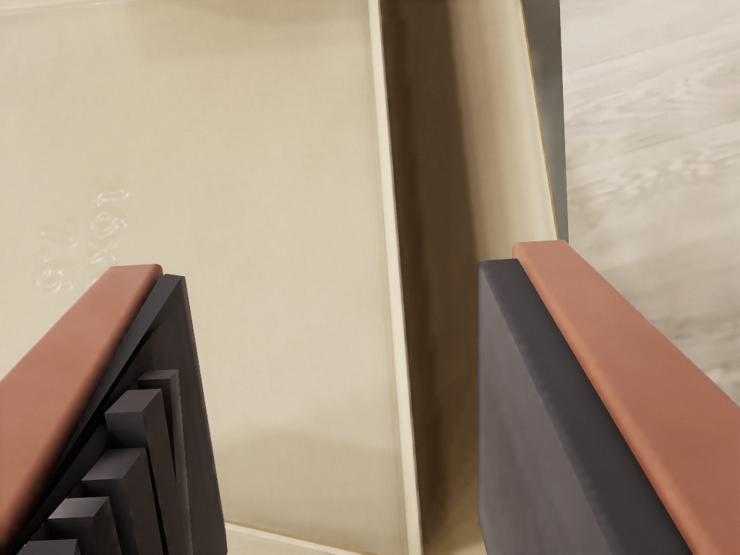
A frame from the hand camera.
distance from camera to the point at (524,128)?
A: 0.14m B: 0.84m C: 0.46m D: 0.25m
Answer: A: 0.14m
distance camera the point at (171,230)
A: 0.32m B: 0.13m C: 0.21m D: 0.09m
Answer: C: 0.21m
how far apart the point at (14,274) and the point at (286,470)
A: 0.09m B: 0.27m C: 0.15m
Answer: A: 0.09m
How far is it from the point at (689,2) over to the point at (48,235)?
A: 1.97m B: 1.19m
Answer: B: 1.19m
Tell me how far it is between the point at (524,128) and the point at (353,38).
A: 0.10m B: 0.14m
Answer: A: 0.10m
